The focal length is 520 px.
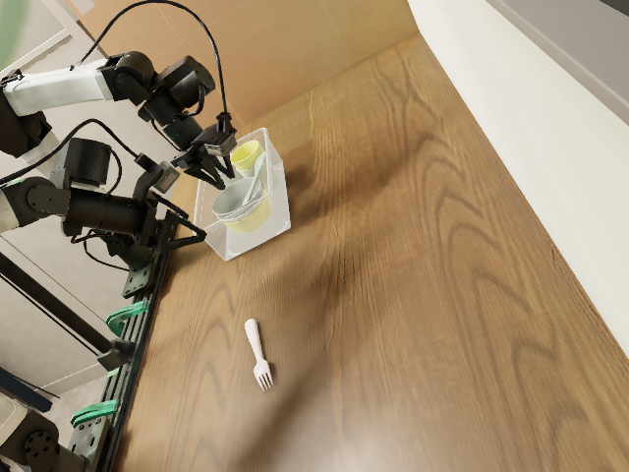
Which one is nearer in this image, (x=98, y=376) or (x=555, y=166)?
(x=555, y=166)

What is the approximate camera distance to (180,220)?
2.607 feet

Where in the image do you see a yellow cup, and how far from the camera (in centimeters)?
[248,154], 118.9 centimeters

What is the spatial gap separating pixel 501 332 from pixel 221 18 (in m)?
1.127

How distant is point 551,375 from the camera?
0.581m

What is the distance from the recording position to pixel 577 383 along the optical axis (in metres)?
0.561

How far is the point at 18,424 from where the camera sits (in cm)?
69.2

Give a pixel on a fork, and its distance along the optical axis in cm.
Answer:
[258,368], 79.5 cm

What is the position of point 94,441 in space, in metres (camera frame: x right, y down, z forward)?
(-0.348, 0.325, 0.817)

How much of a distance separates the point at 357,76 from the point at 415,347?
93.3 cm

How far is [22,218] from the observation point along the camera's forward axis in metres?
0.686

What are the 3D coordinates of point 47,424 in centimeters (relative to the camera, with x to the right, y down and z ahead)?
(-37.3, 26.3, 72.2)

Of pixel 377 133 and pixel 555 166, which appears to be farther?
pixel 377 133

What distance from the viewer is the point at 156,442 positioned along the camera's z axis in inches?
31.97

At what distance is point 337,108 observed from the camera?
133.8 cm

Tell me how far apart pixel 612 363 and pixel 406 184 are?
1.616ft

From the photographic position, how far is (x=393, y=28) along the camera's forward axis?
1.414 m

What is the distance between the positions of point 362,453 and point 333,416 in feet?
0.232

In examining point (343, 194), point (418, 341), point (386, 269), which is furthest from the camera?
point (343, 194)
